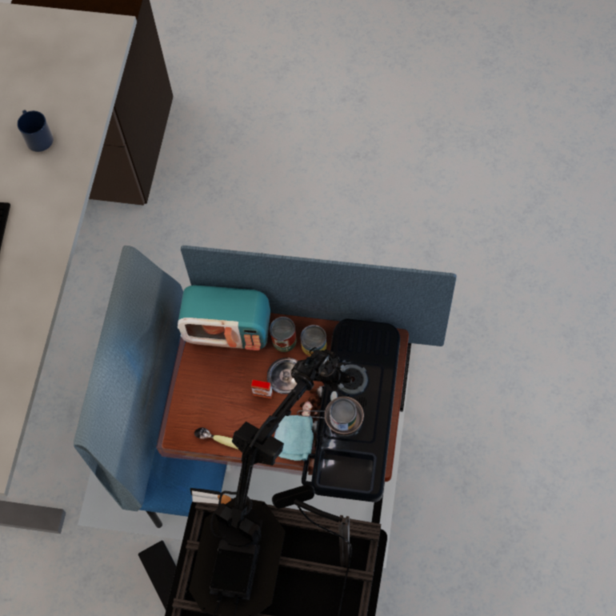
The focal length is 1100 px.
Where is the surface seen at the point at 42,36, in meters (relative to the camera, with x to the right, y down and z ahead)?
(-0.803, -0.820, 3.340)

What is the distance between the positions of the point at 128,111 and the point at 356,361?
1248 mm

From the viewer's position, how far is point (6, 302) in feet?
9.73

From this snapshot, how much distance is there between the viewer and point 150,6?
3.64 m

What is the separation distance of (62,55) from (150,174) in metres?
0.69

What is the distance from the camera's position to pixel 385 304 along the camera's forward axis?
9.282ft

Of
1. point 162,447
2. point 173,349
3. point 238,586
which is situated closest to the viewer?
point 238,586

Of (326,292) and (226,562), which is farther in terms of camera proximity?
(326,292)

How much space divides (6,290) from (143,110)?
0.99m

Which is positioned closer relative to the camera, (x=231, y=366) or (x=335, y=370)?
(x=335, y=370)

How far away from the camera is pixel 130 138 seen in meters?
3.60

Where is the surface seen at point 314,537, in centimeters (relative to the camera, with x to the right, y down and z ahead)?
(1.5, 56.8, 274.0)

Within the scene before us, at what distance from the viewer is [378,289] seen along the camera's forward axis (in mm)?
2754

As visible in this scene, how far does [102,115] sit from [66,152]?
157mm

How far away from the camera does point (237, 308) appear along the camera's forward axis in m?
2.80

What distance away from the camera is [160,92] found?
12.820 feet

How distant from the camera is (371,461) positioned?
276.4cm
